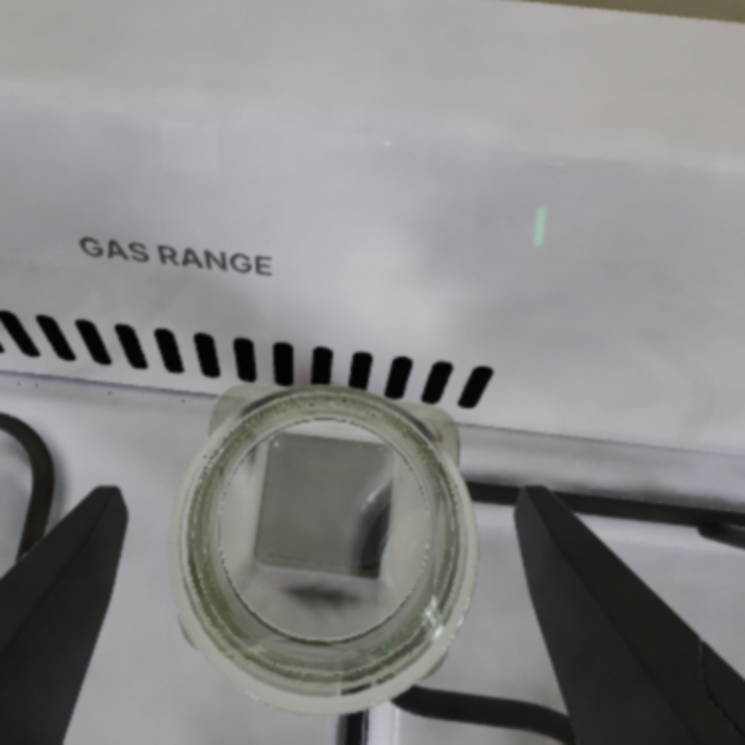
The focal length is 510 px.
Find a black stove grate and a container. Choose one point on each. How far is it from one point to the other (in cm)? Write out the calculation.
Black stove grate: at (42, 500), depth ≈ 17.0 cm
Container: at (290, 516), depth ≈ 16.0 cm
Difference in the image plane ≈ 8.3 cm
Depth difference = 17.0 - 16.0 = 1.0 cm
Distance = sqrt(difference in the image plane^2 + depth difference^2) = sqrt(8.3^2 + 1.0^2) = 8.4 cm
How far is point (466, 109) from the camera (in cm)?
8.9
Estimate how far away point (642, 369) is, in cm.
13.1
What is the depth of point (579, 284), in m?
0.11
